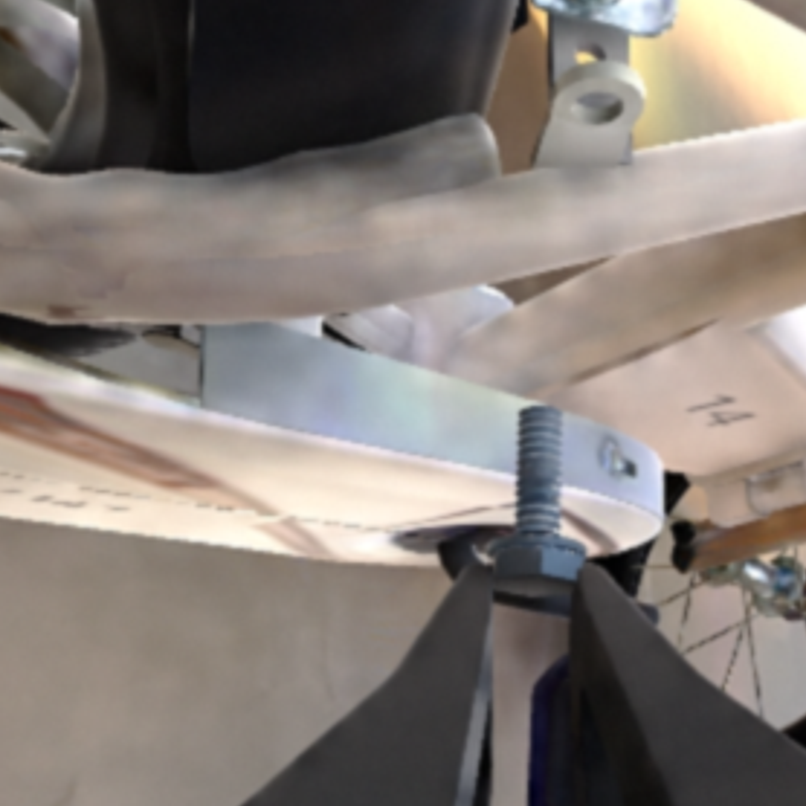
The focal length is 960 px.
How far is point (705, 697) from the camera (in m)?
0.076
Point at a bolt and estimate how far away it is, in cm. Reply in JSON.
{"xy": [514, 563], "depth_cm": 10.9}
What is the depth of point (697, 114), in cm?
117.5
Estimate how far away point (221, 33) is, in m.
0.114
